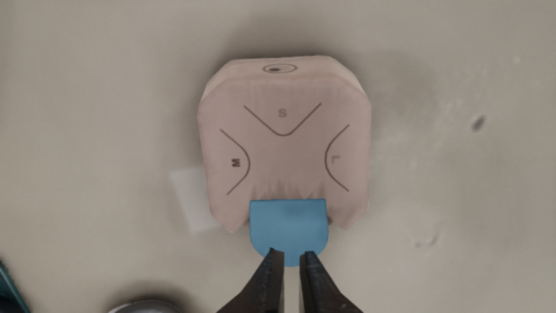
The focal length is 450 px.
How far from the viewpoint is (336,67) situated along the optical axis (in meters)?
0.157

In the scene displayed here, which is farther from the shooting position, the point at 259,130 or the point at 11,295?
the point at 11,295

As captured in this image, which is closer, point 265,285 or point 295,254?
point 265,285

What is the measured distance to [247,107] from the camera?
148 mm

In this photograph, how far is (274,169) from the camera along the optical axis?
6.14 inches

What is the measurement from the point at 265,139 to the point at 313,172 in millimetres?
20

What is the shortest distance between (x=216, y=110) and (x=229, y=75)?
0.013m

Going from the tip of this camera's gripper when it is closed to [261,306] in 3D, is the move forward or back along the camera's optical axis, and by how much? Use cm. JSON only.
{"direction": "back", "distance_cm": 4.4}

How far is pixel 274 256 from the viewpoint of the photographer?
0.132 metres

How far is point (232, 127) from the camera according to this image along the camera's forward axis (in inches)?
5.95

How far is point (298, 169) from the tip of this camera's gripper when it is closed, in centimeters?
2.8

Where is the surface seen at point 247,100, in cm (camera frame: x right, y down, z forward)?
(-1.0, -1.8, 14.7)

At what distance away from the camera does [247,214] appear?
6.45 inches

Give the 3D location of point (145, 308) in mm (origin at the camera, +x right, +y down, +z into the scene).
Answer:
(-60, 69, 207)

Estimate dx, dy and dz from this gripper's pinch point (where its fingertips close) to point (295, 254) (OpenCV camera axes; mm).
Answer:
(3, 8, 29)

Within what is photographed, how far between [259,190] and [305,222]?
2.1cm

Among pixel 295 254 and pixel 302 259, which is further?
pixel 295 254

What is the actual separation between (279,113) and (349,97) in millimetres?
23

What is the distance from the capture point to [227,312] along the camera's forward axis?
92 mm

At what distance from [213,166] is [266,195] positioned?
2.1cm

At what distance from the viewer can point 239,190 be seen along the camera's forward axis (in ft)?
0.525

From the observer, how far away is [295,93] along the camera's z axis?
0.477 feet

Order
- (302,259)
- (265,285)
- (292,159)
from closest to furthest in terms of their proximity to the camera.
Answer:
(265,285), (302,259), (292,159)

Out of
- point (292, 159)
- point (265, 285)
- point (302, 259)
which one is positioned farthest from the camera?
point (292, 159)

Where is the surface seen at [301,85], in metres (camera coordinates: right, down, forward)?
(0.008, -0.023, 0.144)

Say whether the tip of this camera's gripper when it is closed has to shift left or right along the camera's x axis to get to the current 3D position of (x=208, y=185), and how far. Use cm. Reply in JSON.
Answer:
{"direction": "left", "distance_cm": 2.8}
